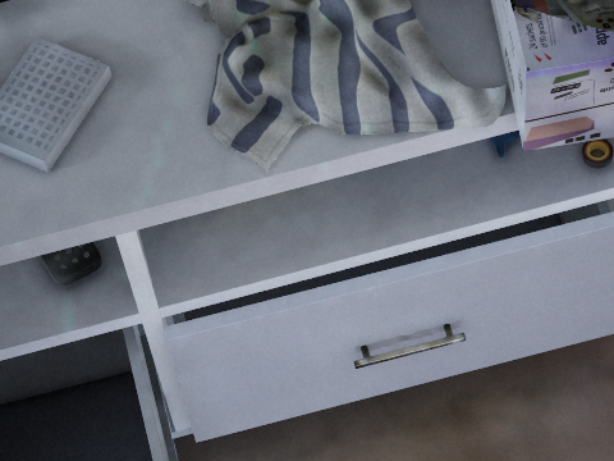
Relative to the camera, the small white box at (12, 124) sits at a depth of 2.18m.
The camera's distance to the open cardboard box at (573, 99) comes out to 2.08m.
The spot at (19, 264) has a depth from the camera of 2.36m.
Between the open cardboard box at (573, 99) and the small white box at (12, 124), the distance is 0.55m.
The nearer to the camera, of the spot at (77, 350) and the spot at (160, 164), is the spot at (160, 164).
